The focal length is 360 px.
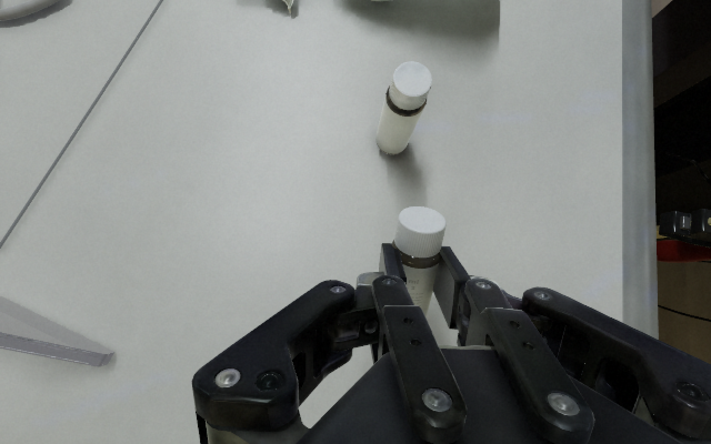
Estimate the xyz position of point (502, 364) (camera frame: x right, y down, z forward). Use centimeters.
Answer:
(3.8, 3.7, 9.1)

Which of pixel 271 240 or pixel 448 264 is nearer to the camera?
pixel 448 264

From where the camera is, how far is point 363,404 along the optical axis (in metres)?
0.078

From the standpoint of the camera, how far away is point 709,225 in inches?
10.60

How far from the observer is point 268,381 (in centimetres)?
7.9

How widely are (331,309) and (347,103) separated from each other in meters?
0.195

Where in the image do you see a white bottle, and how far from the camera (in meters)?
(400, 128), 0.217 meters

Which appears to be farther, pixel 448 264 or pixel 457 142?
pixel 457 142

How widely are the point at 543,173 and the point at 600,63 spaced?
0.356 ft

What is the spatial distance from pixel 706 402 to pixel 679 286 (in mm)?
1239

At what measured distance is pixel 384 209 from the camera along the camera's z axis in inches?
9.96

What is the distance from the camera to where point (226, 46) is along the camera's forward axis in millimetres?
272

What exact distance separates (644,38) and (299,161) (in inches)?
12.06

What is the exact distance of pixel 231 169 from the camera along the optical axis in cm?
25.3

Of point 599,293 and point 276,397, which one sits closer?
point 276,397

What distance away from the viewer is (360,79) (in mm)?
272

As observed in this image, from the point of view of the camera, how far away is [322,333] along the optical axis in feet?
0.406

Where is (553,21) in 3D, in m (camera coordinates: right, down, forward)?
(0.162, -0.163, 0.290)
